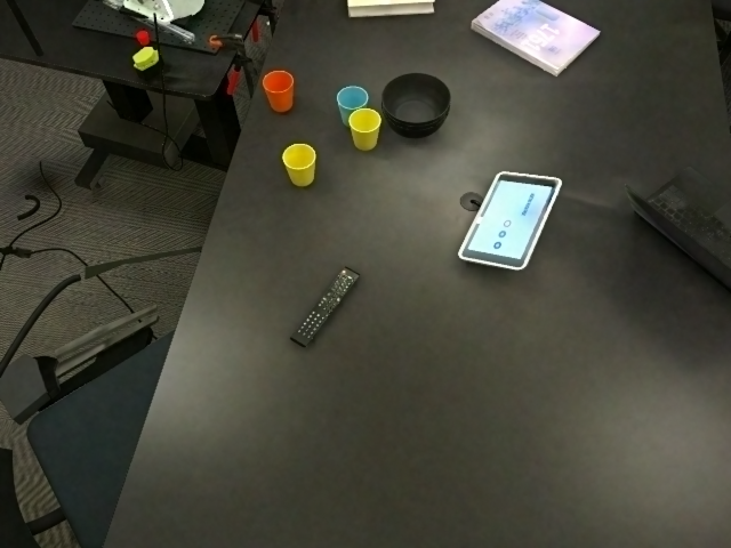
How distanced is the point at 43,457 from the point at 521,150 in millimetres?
1376

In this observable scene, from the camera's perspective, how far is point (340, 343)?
1.41 meters

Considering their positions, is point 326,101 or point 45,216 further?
point 45,216

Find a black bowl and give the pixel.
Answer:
(404, 107)

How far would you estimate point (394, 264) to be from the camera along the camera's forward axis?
1509 millimetres

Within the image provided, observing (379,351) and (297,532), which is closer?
(297,532)

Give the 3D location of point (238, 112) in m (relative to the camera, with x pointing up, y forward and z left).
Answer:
(0.663, 2.736, 0.522)

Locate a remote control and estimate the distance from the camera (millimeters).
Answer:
[318,321], 1421 millimeters

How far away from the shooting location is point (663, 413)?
1326 millimetres

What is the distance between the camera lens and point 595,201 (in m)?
1.59

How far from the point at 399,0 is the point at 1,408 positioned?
174.9cm

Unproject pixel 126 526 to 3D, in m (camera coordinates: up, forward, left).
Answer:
(-0.468, 1.234, 0.443)

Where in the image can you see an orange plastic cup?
[280,97]

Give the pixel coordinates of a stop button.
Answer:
(149, 62)

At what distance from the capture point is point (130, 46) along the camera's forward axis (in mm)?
1854

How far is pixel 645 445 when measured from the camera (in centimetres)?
129.4

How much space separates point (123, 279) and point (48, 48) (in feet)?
2.67

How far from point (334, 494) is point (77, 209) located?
68.52 inches

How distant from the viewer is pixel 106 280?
7.696 ft

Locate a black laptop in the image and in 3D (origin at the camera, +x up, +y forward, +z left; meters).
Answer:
(682, 217), at (0.131, 1.540, -0.732)

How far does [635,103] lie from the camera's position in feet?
5.72

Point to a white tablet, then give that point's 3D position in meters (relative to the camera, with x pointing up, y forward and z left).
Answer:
[511,231], at (0.095, 1.474, -0.322)

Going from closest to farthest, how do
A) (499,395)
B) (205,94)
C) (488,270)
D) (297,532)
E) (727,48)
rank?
1. (297,532)
2. (499,395)
3. (488,270)
4. (205,94)
5. (727,48)
